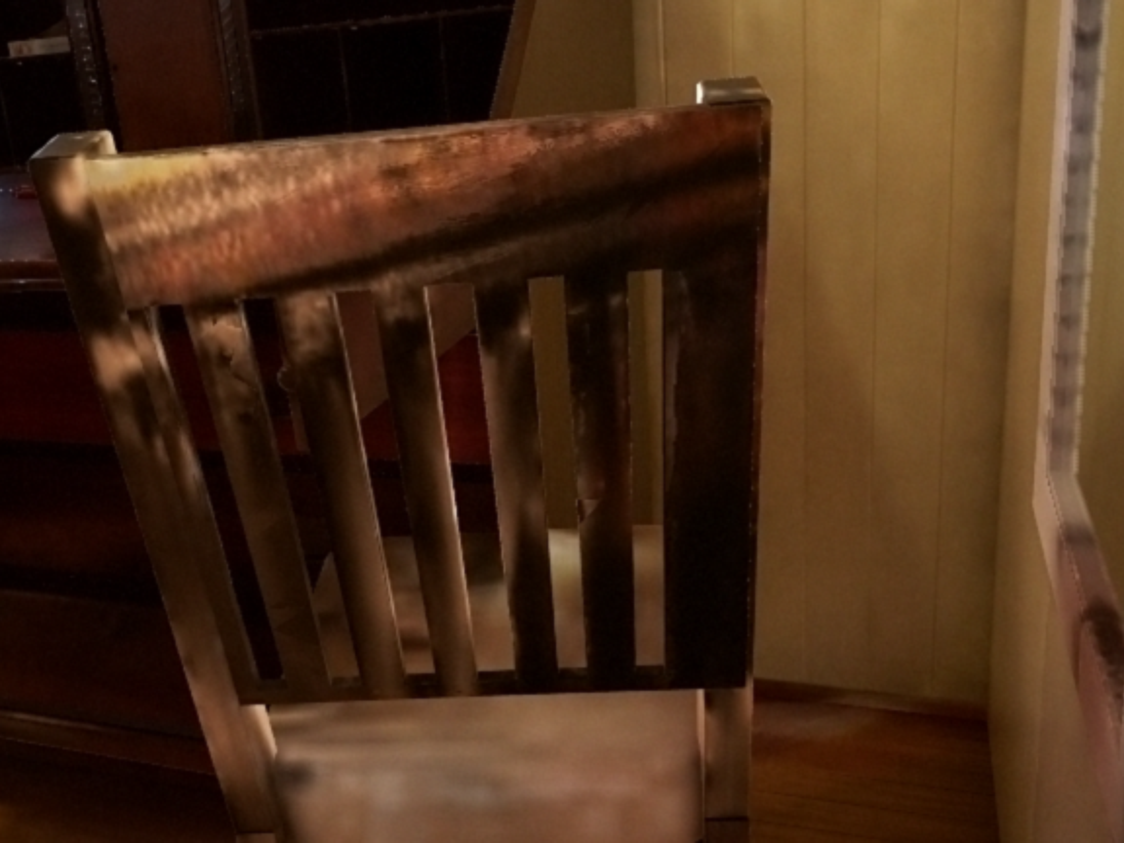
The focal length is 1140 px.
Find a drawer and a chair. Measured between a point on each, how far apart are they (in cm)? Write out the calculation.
Drawer: pixel (20, 619), depth: about 136.2 cm
Chair: pixel (455, 721), depth: about 74.9 cm
Difference across the image: about 52.9 cm
Depth difference = 136.2 - 74.9 = 61.3 cm
Distance = sqrt(difference across the image^2 + depth difference^2) = sqrt(52.9^2 + 61.3^2) = 81.0 cm
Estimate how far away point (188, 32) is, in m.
1.31
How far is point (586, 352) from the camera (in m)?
0.53
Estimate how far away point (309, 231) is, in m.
0.51
